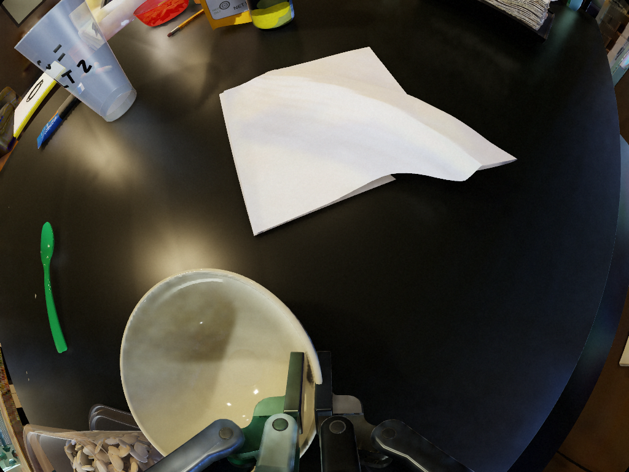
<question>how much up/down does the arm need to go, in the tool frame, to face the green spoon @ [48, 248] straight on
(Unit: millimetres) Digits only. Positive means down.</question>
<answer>-19</answer>
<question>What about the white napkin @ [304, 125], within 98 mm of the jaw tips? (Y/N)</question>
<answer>N</answer>
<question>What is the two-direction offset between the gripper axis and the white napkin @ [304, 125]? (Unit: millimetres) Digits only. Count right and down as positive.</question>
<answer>(-6, -120)</answer>
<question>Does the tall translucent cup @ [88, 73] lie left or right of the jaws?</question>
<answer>left</answer>
